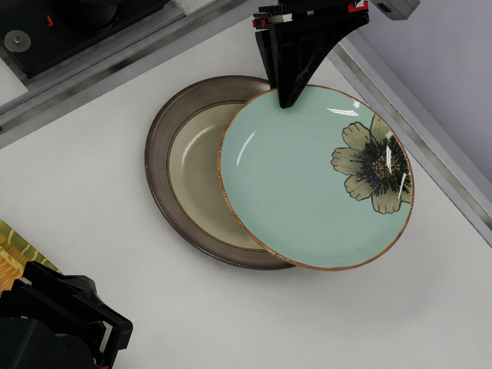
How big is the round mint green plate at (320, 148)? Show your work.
Real size ≈ 19.8 cm
Opposite edges: (243, 105), (388, 249)
Size in pixels = √((388 - 243)² + (249 - 105)²) = 204 px
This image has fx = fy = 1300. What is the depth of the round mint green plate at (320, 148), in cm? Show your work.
Depth = focal length × real size / size in pixels = 1300 × 19.8 / 204 = 126.2 cm
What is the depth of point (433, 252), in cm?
138.1
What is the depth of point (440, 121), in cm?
148.1
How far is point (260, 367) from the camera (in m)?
1.264
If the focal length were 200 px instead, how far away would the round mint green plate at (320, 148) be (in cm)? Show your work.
Depth = focal length × real size / size in pixels = 200 × 19.8 / 204 = 19.4 cm
